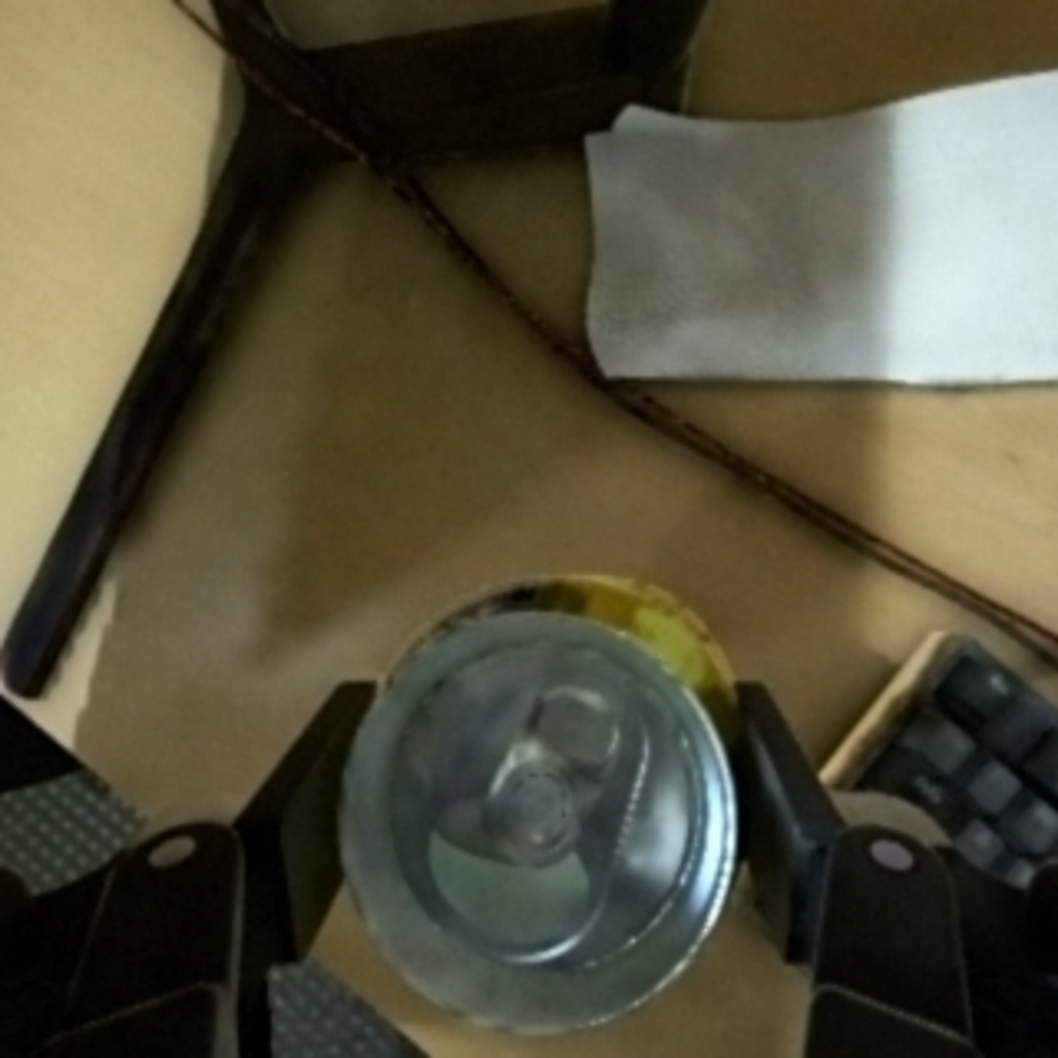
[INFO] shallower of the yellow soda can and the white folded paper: The yellow soda can
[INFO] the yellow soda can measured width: 5.8 cm
